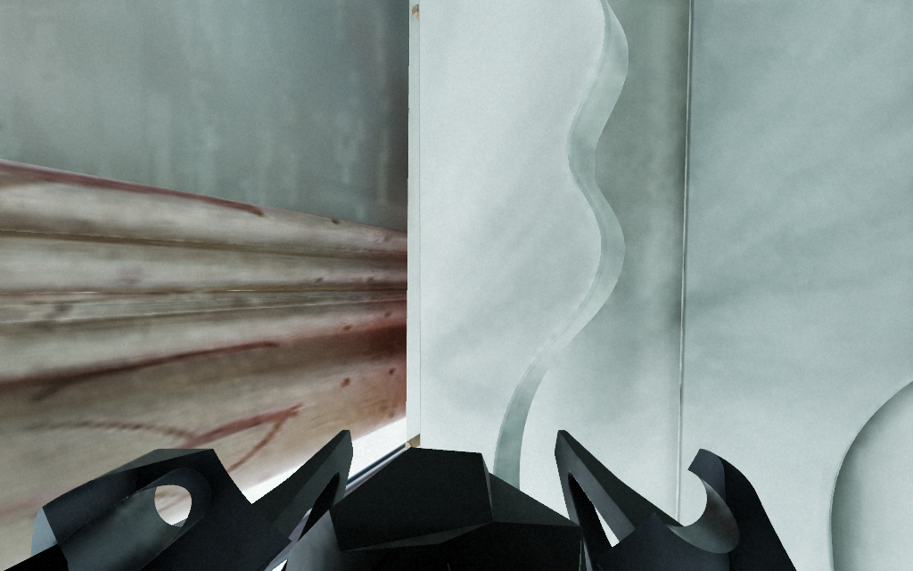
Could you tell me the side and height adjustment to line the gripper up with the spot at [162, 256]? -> Left 295 mm; up 23 mm.
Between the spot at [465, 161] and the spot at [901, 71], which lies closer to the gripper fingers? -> The spot at [465, 161].
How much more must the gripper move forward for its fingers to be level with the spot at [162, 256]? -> 200 mm.
